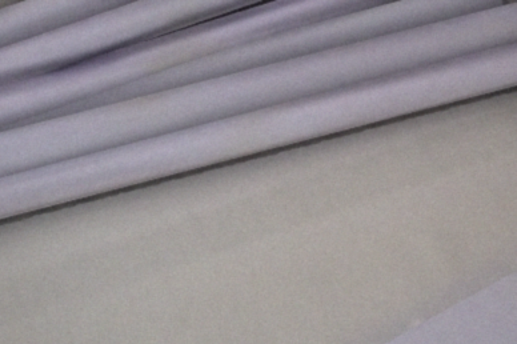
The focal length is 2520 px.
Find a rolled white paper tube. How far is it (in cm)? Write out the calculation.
Pixel: (163, 15)
Endpoints: (18, 42), (29, 77)
Size in pixels = √((29 − 18)² + (77 − 42)²) = 37 px
Real size ≈ 1.0 cm
Distance from the camera = focal length × real size ÷ size in pixels = 2520 × 1.0 ÷ 37 = 68.1 cm
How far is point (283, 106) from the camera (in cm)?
71.6
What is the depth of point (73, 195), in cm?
71.2
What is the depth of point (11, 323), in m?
0.70
